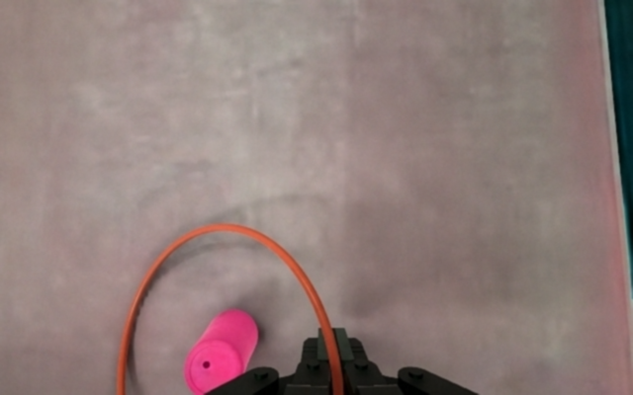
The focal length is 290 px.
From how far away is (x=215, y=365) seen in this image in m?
0.135

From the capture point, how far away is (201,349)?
0.444ft

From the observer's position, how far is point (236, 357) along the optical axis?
0.443 ft

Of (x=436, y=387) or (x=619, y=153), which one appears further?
(x=619, y=153)

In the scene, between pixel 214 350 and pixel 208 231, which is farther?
pixel 208 231

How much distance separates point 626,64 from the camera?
0.195 meters

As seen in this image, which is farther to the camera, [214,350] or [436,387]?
[214,350]

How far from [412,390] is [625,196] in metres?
0.203

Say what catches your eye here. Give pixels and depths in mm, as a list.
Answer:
- orange ring (315, 301): 118 mm

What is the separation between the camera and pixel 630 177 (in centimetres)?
18.9

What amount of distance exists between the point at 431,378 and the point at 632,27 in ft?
0.877

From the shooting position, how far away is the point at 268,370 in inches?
3.96

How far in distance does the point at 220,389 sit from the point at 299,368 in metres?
0.027

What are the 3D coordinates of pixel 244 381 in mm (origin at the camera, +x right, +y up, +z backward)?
(-24, -61, -97)

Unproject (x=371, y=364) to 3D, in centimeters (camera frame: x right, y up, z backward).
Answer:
(2.0, -6.2, -10.8)

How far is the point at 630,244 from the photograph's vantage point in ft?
0.610

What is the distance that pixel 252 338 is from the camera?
16.4cm

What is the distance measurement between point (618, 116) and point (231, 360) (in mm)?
278
